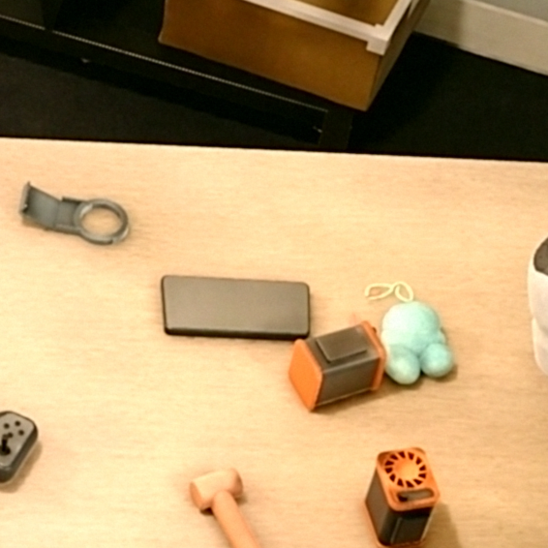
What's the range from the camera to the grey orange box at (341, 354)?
Roughly 286 centimetres
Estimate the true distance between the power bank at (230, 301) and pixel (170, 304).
Roughly 7 centimetres
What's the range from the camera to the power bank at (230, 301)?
Roughly 297 centimetres
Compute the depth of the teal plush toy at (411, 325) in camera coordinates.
Roughly 295 centimetres
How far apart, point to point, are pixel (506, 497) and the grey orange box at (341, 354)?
Roughly 25 centimetres
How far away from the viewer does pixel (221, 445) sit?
Roughly 286 centimetres
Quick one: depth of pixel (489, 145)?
Roughly 426 centimetres
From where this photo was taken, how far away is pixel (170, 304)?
Roughly 295 centimetres
